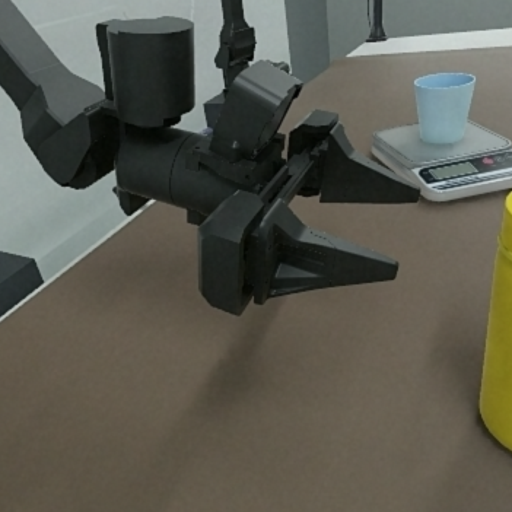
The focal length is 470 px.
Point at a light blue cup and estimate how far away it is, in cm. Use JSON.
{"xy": [445, 105], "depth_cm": 63.0}
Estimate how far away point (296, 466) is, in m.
0.322
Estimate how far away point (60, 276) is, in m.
0.582
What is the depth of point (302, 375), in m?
0.390
